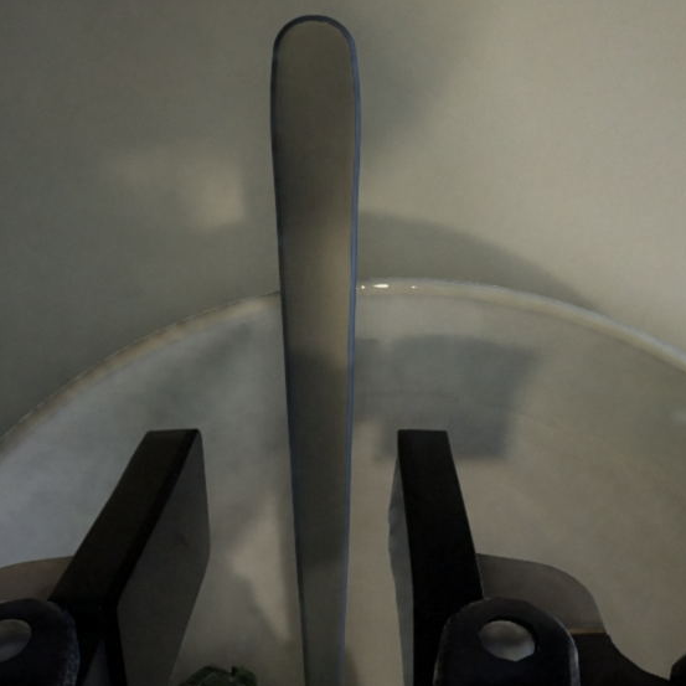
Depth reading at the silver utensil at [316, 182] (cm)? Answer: 12.5 centimetres.
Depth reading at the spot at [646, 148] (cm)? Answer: 18.8 centimetres.
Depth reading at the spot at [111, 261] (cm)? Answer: 19.2 centimetres.
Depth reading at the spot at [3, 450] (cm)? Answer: 13.1 centimetres.
